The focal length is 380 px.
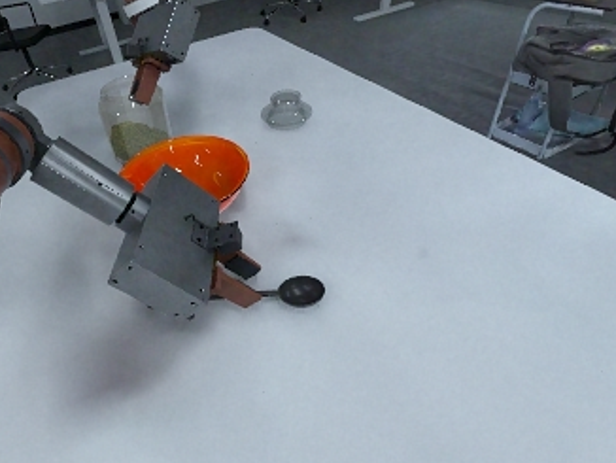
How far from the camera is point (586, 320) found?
47.0 cm

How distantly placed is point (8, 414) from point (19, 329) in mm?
102

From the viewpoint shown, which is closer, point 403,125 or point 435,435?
point 435,435

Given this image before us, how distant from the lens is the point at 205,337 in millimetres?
419

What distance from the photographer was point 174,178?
1.278 ft

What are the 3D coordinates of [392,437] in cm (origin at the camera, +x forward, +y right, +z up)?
(37.4, 5.7, -16.8)

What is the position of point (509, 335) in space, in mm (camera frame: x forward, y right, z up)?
(452, 177, -93)

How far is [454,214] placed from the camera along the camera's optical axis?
1.878 feet

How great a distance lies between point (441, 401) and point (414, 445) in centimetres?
4.8

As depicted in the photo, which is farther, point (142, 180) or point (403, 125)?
point (403, 125)

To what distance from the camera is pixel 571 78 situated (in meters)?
1.611

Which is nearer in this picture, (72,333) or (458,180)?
(72,333)

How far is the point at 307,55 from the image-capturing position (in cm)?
99.9

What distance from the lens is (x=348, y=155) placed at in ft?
2.191

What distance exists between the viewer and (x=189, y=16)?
0.518 metres

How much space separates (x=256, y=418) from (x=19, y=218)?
49.9 centimetres

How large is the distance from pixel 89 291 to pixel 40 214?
0.719 ft
